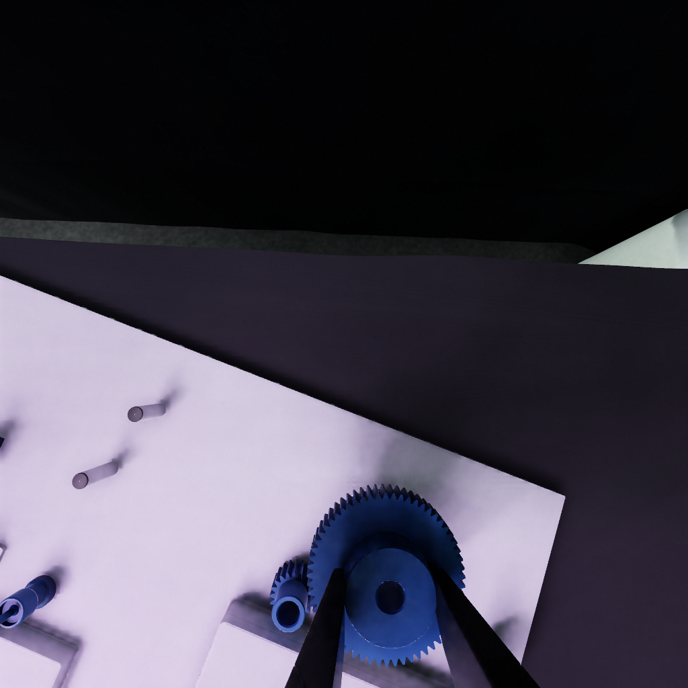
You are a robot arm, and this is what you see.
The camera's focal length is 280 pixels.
the small blue stepped cylinder located at <44, 586> distance from lens = 6 in
point <34, 420> / the small blue stepped cylinder located at <44, 586> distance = 3 in
closer to viewer point <545, 254> vs point <625, 621> = point <625, 621>
point <34, 420> observed depth = 6 in
estimated 3D distance, point <625, 621> to point <66, 576> = 12 in
